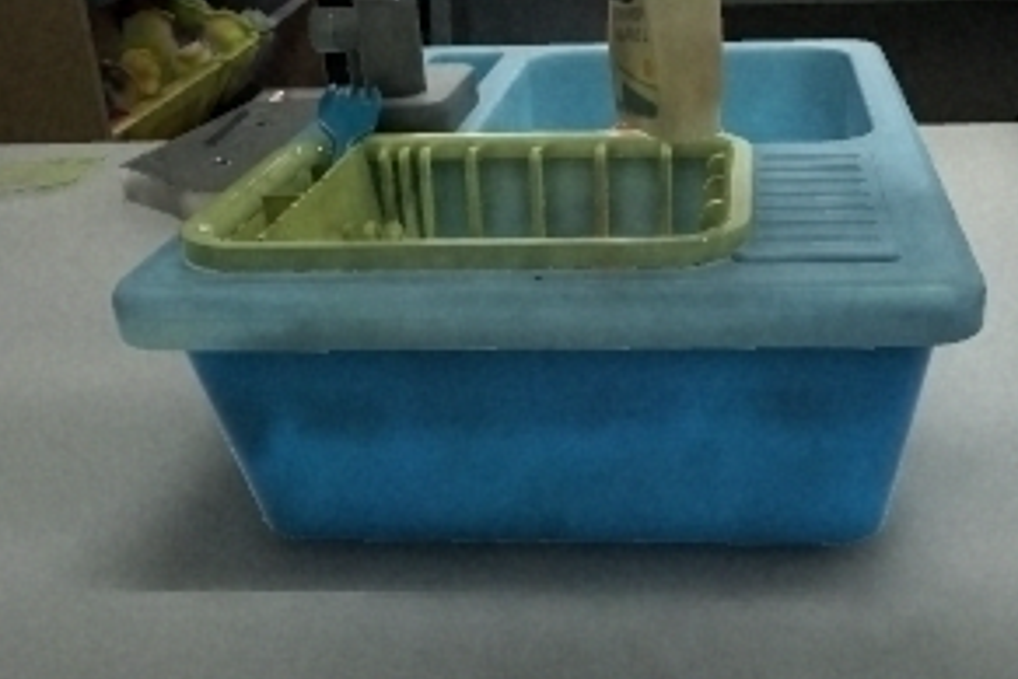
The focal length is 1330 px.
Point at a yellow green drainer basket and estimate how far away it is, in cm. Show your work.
Pixel: (299, 229)
Endpoints: (206, 204), (751, 198)
Apparent size = √((751 − 206)² + (204 − 198)²) = 545 px
Actual size ≈ 18.2 cm
Distance = focal length × actual size / apparent size = 1330 × 18.2 / 545 = 44.4 cm
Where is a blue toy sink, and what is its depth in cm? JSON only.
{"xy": [862, 225], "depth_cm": 43.0}
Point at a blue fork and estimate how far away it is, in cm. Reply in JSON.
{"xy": [344, 131], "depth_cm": 51.9}
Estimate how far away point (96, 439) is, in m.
0.533
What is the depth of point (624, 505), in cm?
44.4
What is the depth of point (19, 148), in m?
0.942
